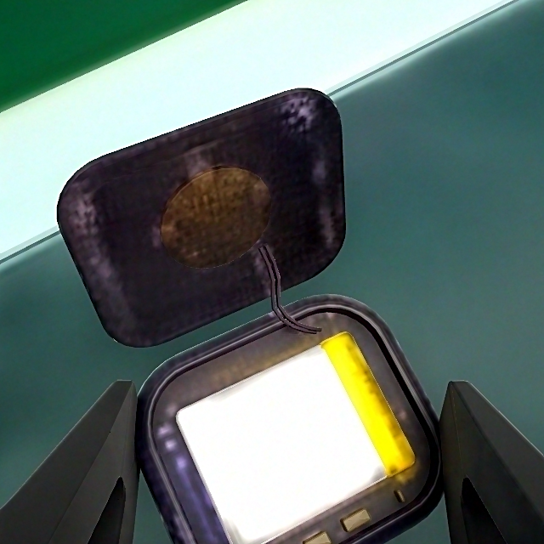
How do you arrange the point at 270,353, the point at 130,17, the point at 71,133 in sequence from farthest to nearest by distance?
the point at 130,17, the point at 71,133, the point at 270,353

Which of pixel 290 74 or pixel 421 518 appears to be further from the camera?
pixel 290 74

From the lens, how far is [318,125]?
9.5 centimetres

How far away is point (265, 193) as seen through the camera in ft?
0.32

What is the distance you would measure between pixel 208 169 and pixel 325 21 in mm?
112

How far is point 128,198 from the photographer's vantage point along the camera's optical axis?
89 millimetres

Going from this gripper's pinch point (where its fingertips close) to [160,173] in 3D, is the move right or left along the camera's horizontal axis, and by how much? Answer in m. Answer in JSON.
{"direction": "left", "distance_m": 0.018}

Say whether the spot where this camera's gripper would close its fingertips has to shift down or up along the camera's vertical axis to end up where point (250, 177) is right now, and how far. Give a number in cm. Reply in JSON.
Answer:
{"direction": "up", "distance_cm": 3.6}

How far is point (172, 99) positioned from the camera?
0.572 ft

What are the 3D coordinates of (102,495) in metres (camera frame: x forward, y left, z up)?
(0.087, 0.023, -0.030)

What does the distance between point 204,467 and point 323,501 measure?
20 millimetres

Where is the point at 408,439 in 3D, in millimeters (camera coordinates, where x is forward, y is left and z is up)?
(113, -24, -29)

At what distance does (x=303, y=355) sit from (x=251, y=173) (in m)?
0.04

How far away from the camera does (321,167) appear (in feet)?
0.33

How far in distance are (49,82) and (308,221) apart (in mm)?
110

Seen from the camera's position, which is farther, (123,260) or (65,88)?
(65,88)

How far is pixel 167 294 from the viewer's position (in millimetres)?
103

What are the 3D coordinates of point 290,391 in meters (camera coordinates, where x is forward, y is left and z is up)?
(0.110, -0.003, -0.020)

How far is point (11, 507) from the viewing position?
0.07 meters

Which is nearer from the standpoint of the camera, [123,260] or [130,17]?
[123,260]

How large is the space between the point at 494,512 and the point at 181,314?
0.178 feet

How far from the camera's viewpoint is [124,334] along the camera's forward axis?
4.03 inches

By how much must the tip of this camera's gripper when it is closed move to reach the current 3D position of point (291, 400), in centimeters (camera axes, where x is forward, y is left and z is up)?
(0.0, 0.0, 0.1)

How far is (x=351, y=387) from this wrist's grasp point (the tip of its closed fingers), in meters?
0.01

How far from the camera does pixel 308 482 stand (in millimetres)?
106

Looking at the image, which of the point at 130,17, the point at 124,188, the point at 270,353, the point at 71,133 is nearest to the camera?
the point at 124,188
